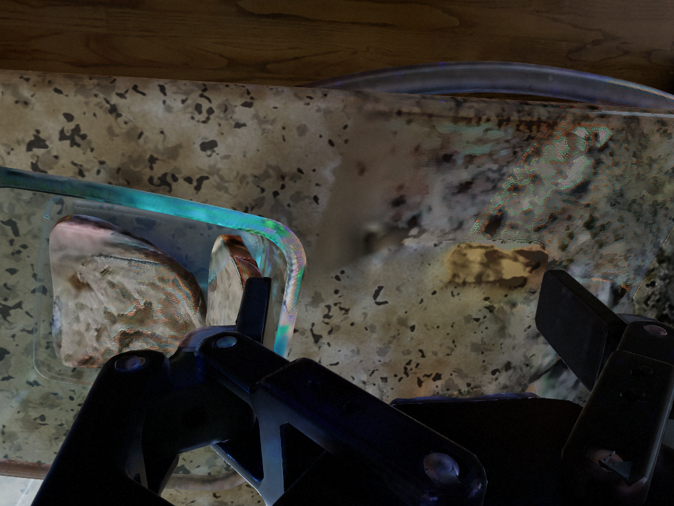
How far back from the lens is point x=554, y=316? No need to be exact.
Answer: about 15 cm
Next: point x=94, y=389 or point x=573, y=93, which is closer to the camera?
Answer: point x=94, y=389
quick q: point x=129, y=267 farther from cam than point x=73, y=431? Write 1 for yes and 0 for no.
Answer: 1
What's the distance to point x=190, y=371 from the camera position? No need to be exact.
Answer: about 11 cm
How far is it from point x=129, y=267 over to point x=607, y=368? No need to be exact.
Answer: about 25 cm
